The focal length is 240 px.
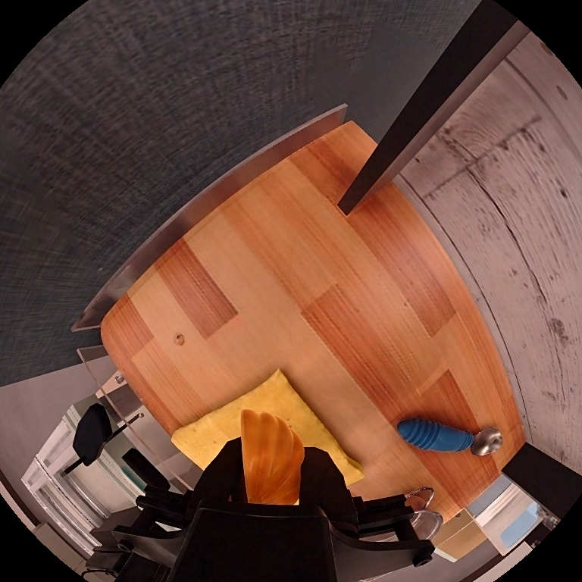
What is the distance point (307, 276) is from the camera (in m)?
0.150

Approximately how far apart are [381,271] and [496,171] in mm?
94

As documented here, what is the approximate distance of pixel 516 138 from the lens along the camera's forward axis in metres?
0.052

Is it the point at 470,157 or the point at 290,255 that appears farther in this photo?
the point at 290,255

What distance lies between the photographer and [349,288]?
15.0 centimetres

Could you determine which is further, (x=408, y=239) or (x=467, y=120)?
(x=408, y=239)

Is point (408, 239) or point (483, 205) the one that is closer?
point (483, 205)

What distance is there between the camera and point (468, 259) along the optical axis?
131mm

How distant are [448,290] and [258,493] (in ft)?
0.548

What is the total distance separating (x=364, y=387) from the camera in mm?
149

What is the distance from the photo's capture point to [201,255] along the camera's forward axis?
0.493 ft

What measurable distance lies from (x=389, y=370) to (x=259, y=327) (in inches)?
3.57

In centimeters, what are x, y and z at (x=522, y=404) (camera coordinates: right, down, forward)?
(21.8, 10.7, 13.8)

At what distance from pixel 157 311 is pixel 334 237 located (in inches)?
5.04

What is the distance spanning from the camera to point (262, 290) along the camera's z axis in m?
0.150

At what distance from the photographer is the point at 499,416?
0.148 metres

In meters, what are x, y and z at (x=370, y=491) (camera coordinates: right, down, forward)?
(0.066, 0.166, 0.147)
